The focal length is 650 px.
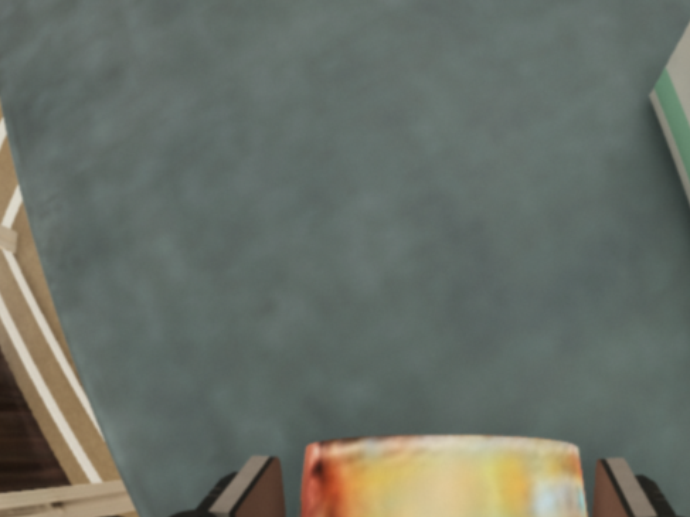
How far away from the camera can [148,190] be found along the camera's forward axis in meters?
0.285

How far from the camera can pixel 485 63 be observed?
273 millimetres

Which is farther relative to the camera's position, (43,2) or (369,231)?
(43,2)

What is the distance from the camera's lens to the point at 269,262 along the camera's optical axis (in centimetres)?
26.6

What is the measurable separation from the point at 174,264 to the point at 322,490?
0.452 ft

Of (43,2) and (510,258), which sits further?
(43,2)

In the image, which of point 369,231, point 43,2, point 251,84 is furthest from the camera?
point 43,2

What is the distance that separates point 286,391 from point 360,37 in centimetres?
15.8

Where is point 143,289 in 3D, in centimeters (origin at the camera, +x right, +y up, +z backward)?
(-8.7, -1.2, -27.3)

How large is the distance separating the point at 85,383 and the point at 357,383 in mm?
121

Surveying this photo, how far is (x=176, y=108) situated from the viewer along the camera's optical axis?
29.4 cm

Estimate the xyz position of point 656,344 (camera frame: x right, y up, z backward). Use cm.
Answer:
(12.0, -3.2, -23.1)

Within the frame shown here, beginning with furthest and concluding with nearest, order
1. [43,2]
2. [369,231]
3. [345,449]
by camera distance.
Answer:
[43,2]
[369,231]
[345,449]

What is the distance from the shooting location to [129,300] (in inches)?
10.76

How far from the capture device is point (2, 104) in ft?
1.043

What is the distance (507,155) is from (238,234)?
0.116 meters

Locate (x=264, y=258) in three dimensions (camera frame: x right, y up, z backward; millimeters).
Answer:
(-33, 0, -267)

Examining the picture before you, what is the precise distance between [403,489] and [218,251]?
0.148m

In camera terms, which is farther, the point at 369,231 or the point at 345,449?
the point at 369,231

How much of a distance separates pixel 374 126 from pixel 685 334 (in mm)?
154

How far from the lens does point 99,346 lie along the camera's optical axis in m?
0.271

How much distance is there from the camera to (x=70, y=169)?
0.973 ft

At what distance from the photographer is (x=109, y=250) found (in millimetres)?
281
